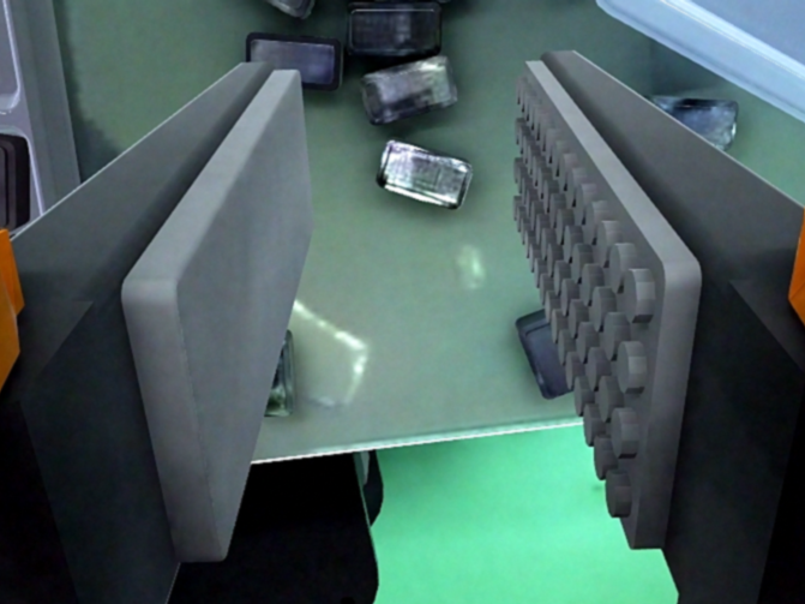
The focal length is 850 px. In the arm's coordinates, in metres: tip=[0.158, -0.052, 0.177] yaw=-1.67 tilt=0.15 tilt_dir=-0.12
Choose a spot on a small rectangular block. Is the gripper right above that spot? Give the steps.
Small rectangular block: pixel (440, 187)
Spot straight below the gripper: (408, 86)
Offset right in the picture ≈ 0.008 m
Offset up in the picture ≈ -0.029 m
Picture right, in the arm's axes = (cos(yaw), sin(yaw)) = (cos(-1.67), sin(-1.67)) = (-0.099, -0.995)
Picture up, in the arm's axes = (-sin(yaw), cos(yaw)) = (0.995, -0.099)
Move = offset right · picture right + offset up · picture up = 0.008 · (-0.099, -0.995) + (-0.029) · (0.995, -0.099) = (-0.030, -0.005) m
New position = tip + move = (0.158, -0.052) + (-0.030, -0.005) = (0.128, -0.057) m
Distance to move = √((-0.030)² + (-0.005)²) = 0.030 m
Lined up (within 0.02 m)? 0.030 ≥ 0.02, so no
